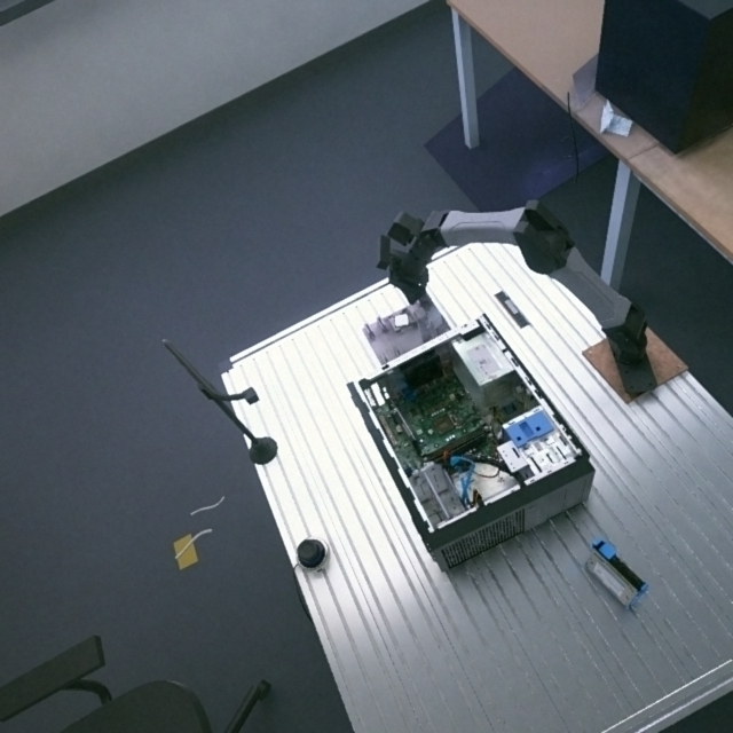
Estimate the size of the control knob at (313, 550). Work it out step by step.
Actual span ≈ 7.7 cm
Edges: (313, 537), (313, 573)
Apparent span = 573 - 537 = 36 px
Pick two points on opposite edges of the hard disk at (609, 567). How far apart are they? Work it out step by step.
Actual span ≈ 12.4 cm
Edges: (591, 549), (640, 598)
Apparent span = √((640 - 591)² + (598 - 549)²) = 69 px
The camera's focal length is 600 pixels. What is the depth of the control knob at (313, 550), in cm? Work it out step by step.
Depth = focal length · actual span / apparent span = 600 · 7.7 / 36 = 128.3 cm
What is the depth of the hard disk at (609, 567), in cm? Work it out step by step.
Depth = focal length · actual span / apparent span = 600 · 12.4 / 69 = 107.8 cm
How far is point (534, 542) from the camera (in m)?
1.269
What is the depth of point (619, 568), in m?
1.071
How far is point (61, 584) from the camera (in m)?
2.289
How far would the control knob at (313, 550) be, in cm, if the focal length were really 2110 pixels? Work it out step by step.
Depth = focal length · actual span / apparent span = 2110 · 7.7 / 36 = 451.3 cm
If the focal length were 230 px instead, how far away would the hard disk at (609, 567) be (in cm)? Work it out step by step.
Depth = focal length · actual span / apparent span = 230 · 12.4 / 69 = 41.3 cm
